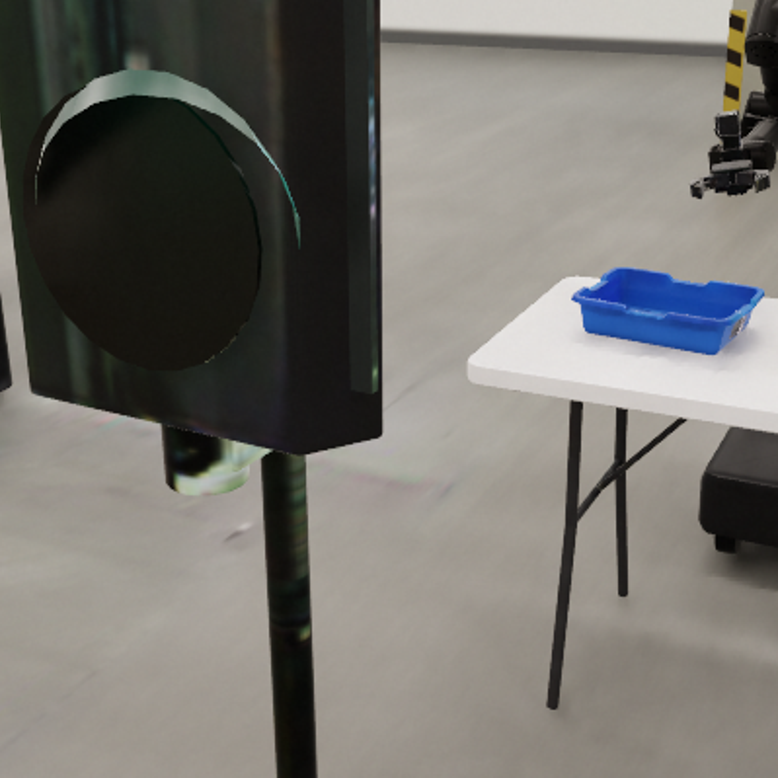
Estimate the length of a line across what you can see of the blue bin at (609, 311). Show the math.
Physical span: about 34.4 cm
Opposite edges: (571, 296), (748, 323)
Span in pixels = sqrt((748 - 571)^2 + (323 - 296)^2) = 179 px
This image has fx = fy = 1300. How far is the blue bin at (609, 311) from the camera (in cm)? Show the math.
Distance = focal length * physical span / span in pixels = 1300 * 34.4 / 179 = 249.8 cm
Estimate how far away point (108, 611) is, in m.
3.055
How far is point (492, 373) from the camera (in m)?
2.396
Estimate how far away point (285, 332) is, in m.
1.036
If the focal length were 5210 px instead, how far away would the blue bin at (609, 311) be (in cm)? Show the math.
Distance = focal length * physical span / span in pixels = 5210 * 34.4 / 179 = 1001.3 cm
